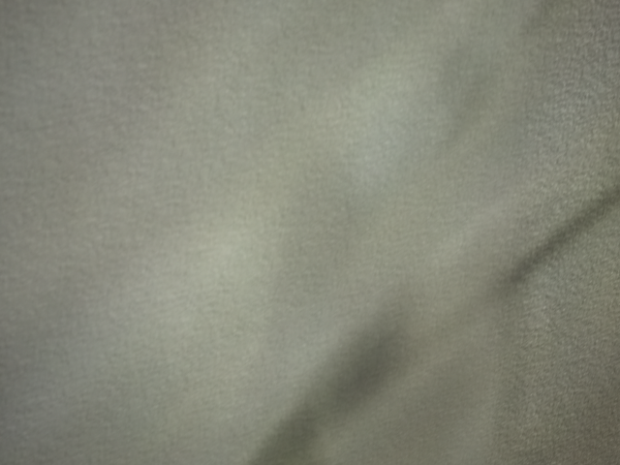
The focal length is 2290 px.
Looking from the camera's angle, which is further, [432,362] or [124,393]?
[432,362]

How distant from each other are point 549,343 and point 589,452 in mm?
211

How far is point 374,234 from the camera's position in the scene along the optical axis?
136.0 centimetres

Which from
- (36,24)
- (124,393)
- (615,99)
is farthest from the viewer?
(615,99)

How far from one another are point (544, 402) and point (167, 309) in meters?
0.540

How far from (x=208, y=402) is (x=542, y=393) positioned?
0.434m

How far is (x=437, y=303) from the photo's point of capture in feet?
4.837

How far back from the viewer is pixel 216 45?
113.1 centimetres

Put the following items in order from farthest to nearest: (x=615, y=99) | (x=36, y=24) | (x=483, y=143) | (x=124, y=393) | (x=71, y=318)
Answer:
(x=615, y=99) > (x=483, y=143) > (x=124, y=393) > (x=71, y=318) > (x=36, y=24)

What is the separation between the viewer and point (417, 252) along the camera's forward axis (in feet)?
4.638

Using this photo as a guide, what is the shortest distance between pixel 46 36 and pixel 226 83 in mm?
149

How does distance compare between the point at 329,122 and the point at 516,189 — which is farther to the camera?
the point at 516,189

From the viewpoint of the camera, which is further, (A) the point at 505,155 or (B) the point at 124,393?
(A) the point at 505,155

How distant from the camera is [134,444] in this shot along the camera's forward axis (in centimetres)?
128.2

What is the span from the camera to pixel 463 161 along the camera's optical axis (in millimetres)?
1394

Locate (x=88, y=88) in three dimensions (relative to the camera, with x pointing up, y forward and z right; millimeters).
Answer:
(67, 1072, -104)

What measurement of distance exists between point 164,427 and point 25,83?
1.052 ft

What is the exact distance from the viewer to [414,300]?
1.447 metres

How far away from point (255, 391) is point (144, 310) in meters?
0.160

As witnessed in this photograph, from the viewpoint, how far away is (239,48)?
1148 mm

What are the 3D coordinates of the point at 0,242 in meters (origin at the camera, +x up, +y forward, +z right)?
(-0.005, 1.086, -0.147)

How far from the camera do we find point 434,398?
5.086 ft

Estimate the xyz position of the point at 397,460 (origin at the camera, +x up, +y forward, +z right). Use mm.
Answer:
(-156, 1560, 60)
